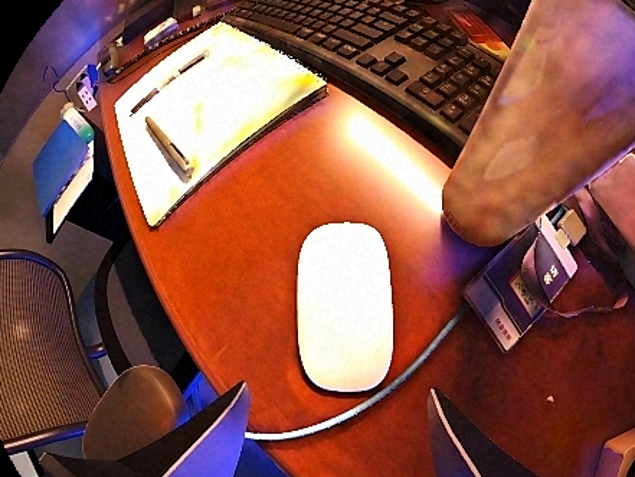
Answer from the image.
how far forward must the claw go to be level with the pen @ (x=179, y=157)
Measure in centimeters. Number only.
14.0

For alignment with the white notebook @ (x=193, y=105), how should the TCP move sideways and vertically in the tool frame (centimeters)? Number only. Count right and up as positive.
-17.7, +17.1

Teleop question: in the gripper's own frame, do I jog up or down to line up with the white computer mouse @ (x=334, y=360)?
down

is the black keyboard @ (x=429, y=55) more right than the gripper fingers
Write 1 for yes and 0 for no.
1

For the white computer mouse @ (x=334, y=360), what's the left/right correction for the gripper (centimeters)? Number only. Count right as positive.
-0.7

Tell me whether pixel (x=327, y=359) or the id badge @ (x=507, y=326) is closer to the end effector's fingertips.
pixel (x=327, y=359)

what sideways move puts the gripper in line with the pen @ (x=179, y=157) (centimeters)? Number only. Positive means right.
-15.6

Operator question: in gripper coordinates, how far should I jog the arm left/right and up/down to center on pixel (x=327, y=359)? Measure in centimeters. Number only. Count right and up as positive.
-1.2, -2.5

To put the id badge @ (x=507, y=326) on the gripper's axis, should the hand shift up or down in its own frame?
down

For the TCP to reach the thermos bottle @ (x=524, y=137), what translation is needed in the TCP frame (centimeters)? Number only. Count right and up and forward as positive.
+7.2, +10.1, +2.3

